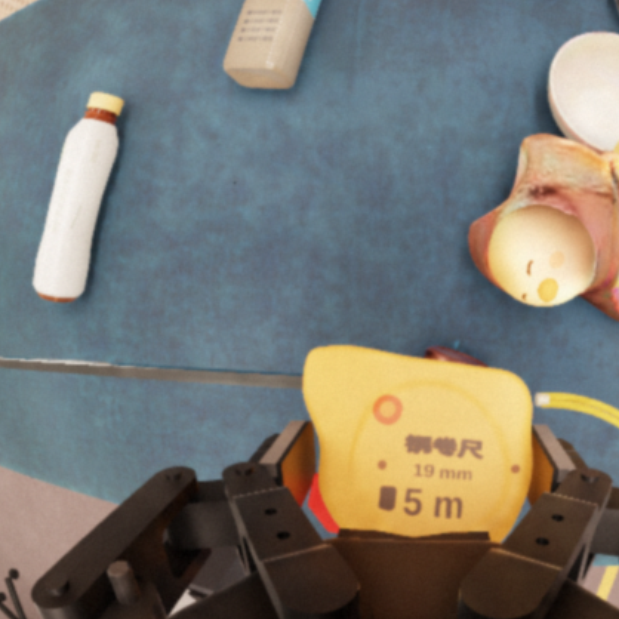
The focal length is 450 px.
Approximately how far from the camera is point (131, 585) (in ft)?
0.232

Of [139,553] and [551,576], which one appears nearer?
[551,576]

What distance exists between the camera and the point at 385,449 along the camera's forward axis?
0.418 feet

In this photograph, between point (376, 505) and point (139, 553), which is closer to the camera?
point (139, 553)

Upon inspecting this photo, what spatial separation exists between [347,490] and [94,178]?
0.442 metres

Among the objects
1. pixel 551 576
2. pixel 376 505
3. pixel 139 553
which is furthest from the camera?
pixel 376 505

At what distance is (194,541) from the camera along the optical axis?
0.348ft

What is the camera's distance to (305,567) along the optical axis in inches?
2.38

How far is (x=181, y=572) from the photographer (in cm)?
9.7

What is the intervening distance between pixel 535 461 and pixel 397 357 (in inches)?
2.12

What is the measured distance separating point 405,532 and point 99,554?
84mm

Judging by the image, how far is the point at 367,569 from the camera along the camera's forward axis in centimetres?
7.0

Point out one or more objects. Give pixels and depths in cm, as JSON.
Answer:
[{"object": "square bottle", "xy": [265, 33], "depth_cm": 36.0}, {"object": "plush toy", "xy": [618, 211], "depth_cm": 24.8}, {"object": "yellow tape measure", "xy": [406, 468], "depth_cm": 12.4}]

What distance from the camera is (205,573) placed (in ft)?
1.715

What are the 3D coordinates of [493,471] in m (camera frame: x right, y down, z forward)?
(0.053, 0.047, 0.117)

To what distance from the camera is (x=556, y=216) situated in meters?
0.257

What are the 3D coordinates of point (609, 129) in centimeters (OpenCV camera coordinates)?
(25.8, -17.6, 32.6)

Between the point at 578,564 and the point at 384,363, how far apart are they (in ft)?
0.274
